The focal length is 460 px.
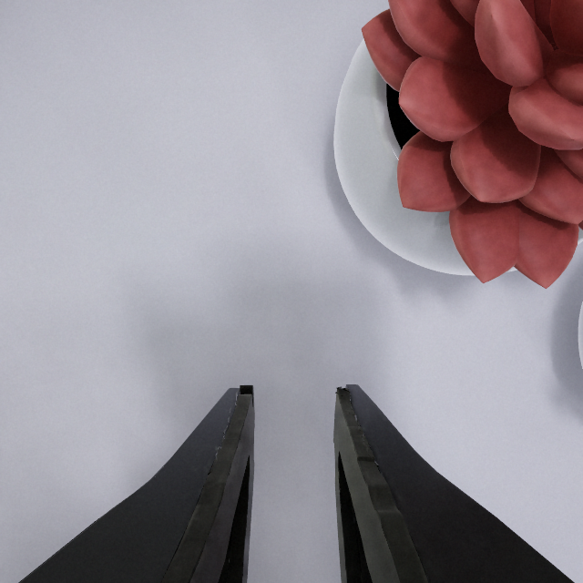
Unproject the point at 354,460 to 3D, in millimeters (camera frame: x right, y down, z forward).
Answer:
(9, 24, 67)

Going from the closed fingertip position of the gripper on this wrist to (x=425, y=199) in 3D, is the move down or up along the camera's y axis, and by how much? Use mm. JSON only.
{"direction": "up", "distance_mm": 41}

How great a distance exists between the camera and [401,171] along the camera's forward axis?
0.079 m

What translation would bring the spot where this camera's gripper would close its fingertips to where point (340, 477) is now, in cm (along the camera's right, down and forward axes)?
(0.9, 1.0, -1.0)

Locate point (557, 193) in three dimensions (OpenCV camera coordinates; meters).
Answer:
(0.043, -0.016, 0.074)

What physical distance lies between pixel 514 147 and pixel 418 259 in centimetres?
3.2

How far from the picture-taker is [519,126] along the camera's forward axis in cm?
6.5

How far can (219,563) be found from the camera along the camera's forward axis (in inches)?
2.20

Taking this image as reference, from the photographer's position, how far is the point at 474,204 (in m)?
0.079

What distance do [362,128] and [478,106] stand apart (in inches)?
0.85

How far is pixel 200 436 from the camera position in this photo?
7.3 cm

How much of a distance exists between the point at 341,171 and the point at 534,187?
1.61 inches

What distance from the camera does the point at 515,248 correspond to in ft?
0.254

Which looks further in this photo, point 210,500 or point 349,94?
point 349,94

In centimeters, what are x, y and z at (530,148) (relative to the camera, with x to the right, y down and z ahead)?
(3.9, -2.3, 7.5)

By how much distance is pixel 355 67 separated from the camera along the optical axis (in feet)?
0.303

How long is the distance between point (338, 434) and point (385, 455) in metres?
0.024

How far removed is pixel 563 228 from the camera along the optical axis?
7.8 cm

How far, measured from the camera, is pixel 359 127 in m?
0.089

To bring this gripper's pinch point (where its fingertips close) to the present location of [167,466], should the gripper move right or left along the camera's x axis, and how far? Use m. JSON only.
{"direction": "left", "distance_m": 0.018}

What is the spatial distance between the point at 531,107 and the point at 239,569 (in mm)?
85

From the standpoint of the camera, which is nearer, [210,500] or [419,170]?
[210,500]

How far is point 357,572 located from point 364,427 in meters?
0.026

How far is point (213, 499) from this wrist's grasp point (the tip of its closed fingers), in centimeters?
4.4
